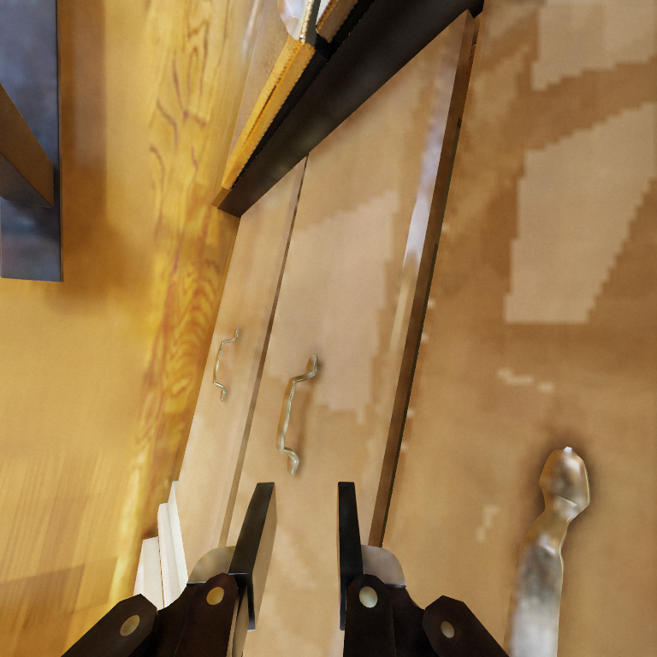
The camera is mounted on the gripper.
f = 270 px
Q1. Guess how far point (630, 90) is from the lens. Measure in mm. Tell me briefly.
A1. Close to 116mm.

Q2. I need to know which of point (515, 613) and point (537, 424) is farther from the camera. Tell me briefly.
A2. Point (537, 424) is further.

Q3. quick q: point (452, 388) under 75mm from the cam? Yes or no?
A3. No

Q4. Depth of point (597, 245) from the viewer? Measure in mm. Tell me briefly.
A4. Roughly 115mm.

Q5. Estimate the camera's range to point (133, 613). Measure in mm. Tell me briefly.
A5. I'd estimate 67mm.

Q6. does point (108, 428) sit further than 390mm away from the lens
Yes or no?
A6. Yes

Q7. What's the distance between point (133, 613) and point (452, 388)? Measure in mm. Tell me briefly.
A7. 152mm

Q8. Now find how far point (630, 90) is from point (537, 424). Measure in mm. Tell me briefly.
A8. Estimated: 150mm.

